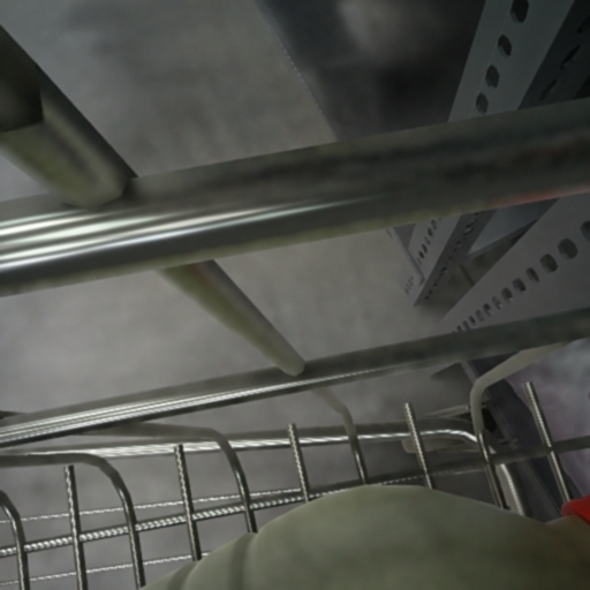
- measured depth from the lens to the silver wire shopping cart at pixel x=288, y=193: 0.8 in
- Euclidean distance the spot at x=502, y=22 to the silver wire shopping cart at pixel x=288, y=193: 8.6 in
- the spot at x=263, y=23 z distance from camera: 23.1 in
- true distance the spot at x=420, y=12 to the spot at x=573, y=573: 23.1 in
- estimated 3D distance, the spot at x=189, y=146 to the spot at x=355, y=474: 18.2 in
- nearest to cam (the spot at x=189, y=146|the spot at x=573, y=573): the spot at x=573, y=573
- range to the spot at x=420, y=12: 21.7 in
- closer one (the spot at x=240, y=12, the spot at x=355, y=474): the spot at x=355, y=474
